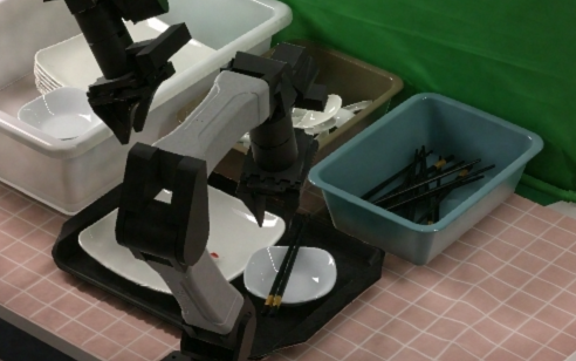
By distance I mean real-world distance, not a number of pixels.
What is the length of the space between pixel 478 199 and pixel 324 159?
235 millimetres

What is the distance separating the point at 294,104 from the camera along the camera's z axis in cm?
252.9

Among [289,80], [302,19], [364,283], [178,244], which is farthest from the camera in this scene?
[302,19]

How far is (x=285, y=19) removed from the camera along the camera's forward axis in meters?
3.041

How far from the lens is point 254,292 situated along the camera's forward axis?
2654 mm

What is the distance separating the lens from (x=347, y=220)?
9.183 ft

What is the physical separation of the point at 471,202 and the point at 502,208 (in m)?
0.157

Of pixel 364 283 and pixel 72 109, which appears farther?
pixel 72 109

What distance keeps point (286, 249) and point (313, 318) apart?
0.160 m

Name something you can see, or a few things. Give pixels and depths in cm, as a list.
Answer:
- black chopstick (283, 264): 270.0 cm

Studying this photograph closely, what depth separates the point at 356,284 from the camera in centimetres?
267.5

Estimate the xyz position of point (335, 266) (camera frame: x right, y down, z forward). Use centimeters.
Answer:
(6.5, 11.8, 270.4)

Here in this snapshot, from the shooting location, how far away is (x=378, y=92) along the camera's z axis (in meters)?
3.021

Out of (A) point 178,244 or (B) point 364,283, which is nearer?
(A) point 178,244

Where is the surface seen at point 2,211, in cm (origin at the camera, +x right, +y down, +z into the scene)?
(-41.7, 4.5, 287.5)

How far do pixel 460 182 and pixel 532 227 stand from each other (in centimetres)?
14.6

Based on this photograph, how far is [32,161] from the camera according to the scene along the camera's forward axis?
285.0cm

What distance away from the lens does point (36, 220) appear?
2855mm
